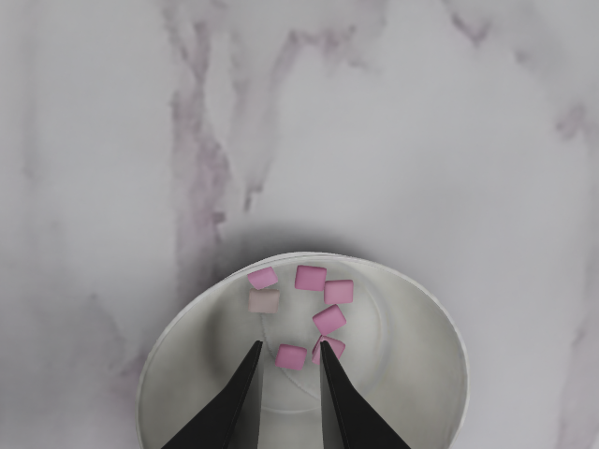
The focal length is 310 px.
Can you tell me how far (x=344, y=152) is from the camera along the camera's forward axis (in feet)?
0.47

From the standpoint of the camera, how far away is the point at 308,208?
0.15 meters

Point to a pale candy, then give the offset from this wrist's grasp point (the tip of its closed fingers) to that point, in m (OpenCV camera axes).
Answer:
[269,299], offset (-0.011, -0.013, 0.032)

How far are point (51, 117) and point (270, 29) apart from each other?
0.324 feet

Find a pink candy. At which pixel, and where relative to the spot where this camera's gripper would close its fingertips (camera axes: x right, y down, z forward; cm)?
(295, 362), offset (0.1, 2.0, 4.0)

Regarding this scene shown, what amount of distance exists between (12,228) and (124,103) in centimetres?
7.4

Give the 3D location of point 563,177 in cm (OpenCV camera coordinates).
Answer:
(13.5, -2.4, 15.8)

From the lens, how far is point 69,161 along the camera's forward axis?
133 millimetres

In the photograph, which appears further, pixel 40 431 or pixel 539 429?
pixel 539 429

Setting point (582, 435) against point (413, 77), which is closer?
point (413, 77)

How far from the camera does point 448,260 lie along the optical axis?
0.16 m

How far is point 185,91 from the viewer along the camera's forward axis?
5.19 inches

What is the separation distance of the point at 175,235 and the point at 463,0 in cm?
16.6

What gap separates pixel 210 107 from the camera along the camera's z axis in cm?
13.4

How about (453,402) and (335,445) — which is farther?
(453,402)

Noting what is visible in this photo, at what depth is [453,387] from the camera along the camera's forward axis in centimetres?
12.4

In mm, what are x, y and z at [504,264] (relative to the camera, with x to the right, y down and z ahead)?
(109, 21, 165)

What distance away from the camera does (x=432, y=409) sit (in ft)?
0.44

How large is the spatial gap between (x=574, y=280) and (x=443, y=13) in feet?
0.51
